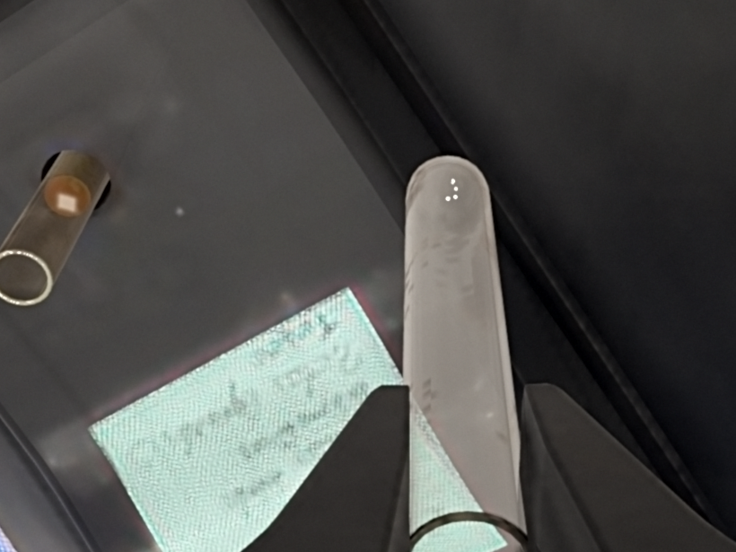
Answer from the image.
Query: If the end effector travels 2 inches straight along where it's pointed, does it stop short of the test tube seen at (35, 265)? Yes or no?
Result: yes
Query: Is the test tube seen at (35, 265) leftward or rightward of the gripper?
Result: left
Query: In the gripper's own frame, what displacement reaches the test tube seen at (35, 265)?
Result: left by 3.1 inches, down by 1.8 inches, forward by 4.3 inches
